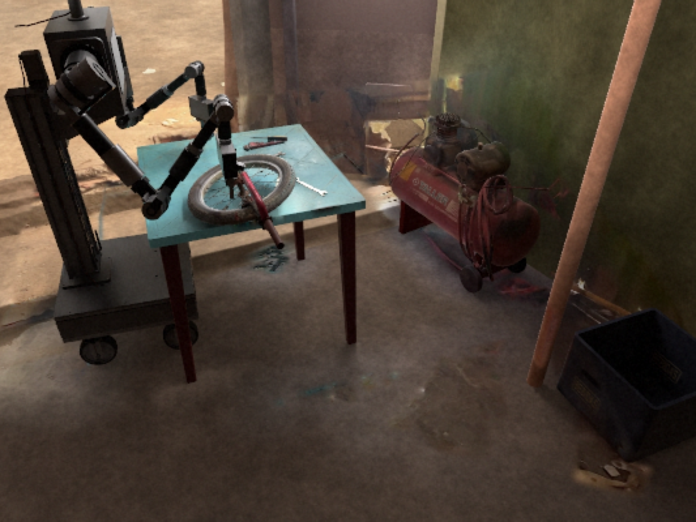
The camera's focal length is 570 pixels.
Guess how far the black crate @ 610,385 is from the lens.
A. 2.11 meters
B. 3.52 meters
A
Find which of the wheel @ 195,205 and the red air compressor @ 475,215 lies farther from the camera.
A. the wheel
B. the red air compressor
B
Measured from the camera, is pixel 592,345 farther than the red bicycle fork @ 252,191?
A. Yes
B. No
A
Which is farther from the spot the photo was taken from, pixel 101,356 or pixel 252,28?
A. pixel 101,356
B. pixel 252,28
B
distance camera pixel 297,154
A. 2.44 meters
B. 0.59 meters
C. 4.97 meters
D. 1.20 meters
A
